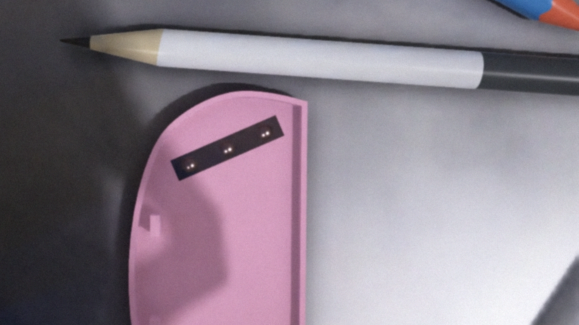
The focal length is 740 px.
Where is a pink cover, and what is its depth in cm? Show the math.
Pixel: (249, 250)
Endpoints: (128, 274), (305, 276)
Apparent size = sqrt((305 - 128)^2 + (276 - 274)^2) = 177 px
Actual size ≈ 3.4 cm
Distance = focal length * actual size / apparent size = 740 * 3.4 / 177 = 14.2 cm
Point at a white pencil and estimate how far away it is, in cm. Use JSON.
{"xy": [489, 66], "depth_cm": 14.0}
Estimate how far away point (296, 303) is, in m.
0.145
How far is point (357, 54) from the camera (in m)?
0.140
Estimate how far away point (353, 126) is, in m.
0.147
